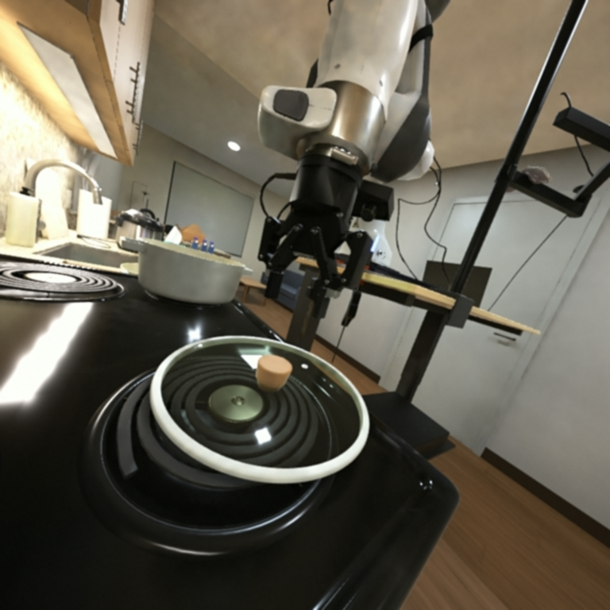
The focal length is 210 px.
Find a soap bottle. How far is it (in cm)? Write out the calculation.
Position in the image: (19, 214)
Edges: (19, 246), (24, 187)
Apparent size = sqrt((24 - 19)^2 + (246 - 187)^2) = 59 px
Physical size ≈ 20.9 cm
Depth = focal length * physical size / apparent size = 210 * 20.9 / 59 = 74.4 cm
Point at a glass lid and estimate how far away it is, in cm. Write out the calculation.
Position in the image: (317, 430)
Edges: (151, 382), (367, 436)
Apparent size = sqrt((367 - 151)^2 + (436 - 382)^2) = 223 px
Physical size ≈ 21.4 cm
Depth = focal length * physical size / apparent size = 210 * 21.4 / 223 = 20.2 cm
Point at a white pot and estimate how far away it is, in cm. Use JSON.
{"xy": [207, 274], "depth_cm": 46.3}
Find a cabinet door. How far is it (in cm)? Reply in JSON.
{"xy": [117, 100], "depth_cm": 72.4}
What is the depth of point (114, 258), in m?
1.230
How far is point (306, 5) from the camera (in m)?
1.176
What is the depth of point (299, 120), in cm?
19.1
